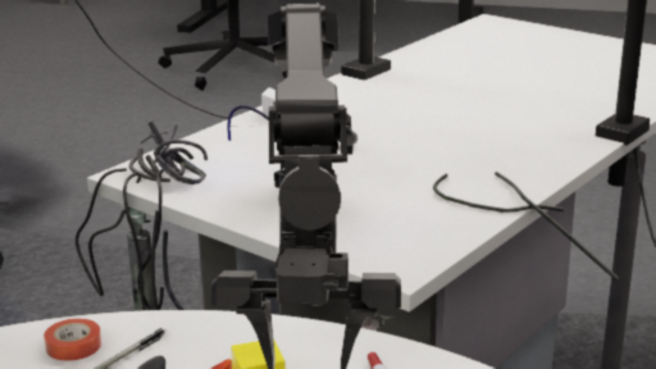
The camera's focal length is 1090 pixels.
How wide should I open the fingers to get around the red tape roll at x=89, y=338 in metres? 0.06
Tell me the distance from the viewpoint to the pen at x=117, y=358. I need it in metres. 1.27
